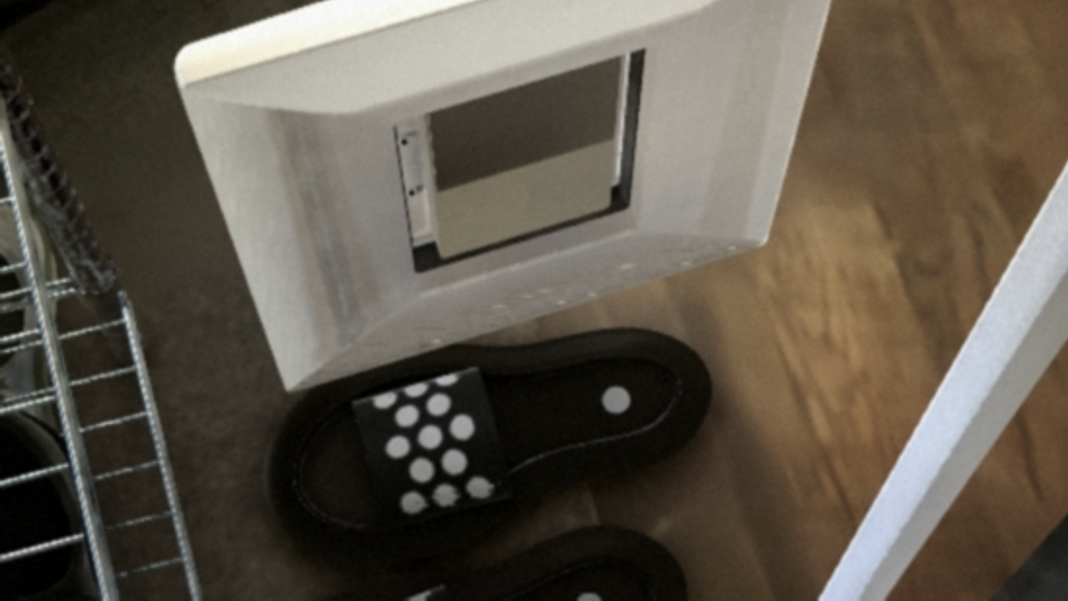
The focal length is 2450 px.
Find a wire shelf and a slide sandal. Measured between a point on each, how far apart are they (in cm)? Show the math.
Wire shelf: at (104, 292), depth ≈ 146.1 cm
Slide sandal: at (563, 401), depth ≈ 159.1 cm
Difference across the image ≈ 28.1 cm
Depth difference = 159.1 - 146.1 = 13.0 cm
Total distance = √(difference across the image² + depth difference²) = √(28.1² + 13.0²) = 31.0 cm
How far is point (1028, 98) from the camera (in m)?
1.70
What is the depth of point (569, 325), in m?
1.64
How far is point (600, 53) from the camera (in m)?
0.30
